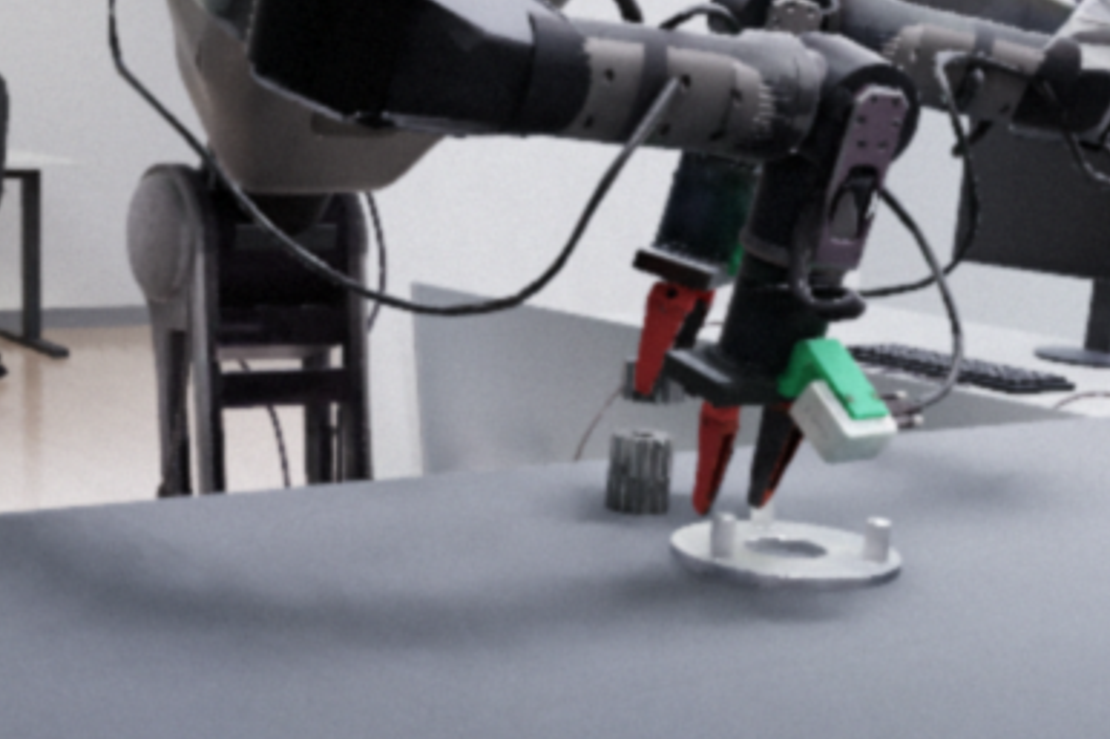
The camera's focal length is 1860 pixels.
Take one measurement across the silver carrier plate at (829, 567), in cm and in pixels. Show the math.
True size ~ 13.6 cm
Opposite edges: (693, 524), (899, 566)
Size in the image = sqrt((899 - 693)**2 + (566 - 524)**2) = 210 px
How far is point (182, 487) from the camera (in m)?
1.60
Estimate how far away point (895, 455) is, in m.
1.47
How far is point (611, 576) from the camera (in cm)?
107.8
